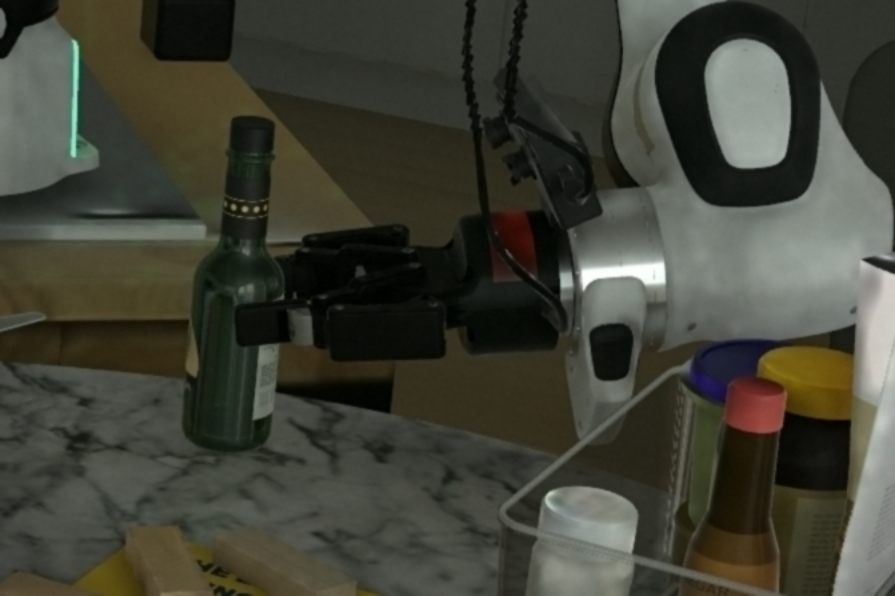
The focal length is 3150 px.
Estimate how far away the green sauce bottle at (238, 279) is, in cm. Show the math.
Actual size ≈ 16.0 cm
Opposite edges: (223, 453), (250, 153)
Size in pixels = sqrt((250 - 223)^2 + (453 - 153)^2) = 301 px
Distance from the camera = focal length * actual size / size in pixels = 3150 * 16.0 / 301 = 167.4 cm
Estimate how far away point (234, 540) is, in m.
1.488
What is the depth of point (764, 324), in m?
1.656
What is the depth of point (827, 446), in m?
1.365
